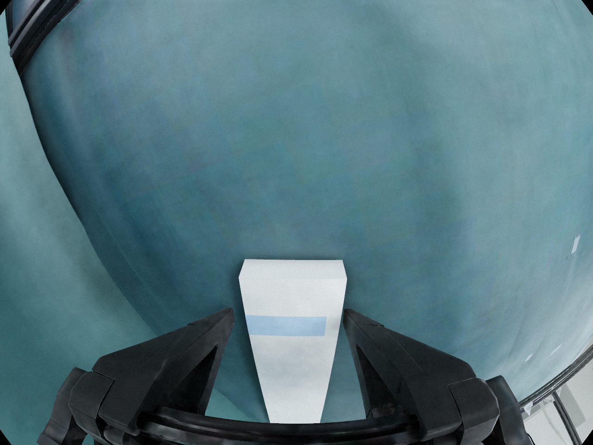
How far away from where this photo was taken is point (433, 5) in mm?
72

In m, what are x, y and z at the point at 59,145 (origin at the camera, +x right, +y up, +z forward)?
(-0.142, 0.046, 0.096)

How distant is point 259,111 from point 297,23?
43 millimetres

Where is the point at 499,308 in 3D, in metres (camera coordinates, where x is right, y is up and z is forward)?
(0.172, -0.073, 0.153)

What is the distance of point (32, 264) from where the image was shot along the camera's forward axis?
0.296ft

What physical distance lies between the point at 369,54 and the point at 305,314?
0.428ft

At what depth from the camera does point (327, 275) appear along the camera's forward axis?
0.118 m

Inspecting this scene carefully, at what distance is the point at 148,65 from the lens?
0.287 ft

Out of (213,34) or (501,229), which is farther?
(501,229)

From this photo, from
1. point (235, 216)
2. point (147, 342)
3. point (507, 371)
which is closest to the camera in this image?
point (147, 342)

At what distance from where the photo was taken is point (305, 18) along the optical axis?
0.265 feet

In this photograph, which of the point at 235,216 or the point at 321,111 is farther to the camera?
the point at 235,216

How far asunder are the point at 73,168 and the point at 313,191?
14.0cm

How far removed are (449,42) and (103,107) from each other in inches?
6.95

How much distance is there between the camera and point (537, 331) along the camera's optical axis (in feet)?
0.586

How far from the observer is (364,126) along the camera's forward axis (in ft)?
0.332

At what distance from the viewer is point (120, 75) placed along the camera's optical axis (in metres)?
0.088
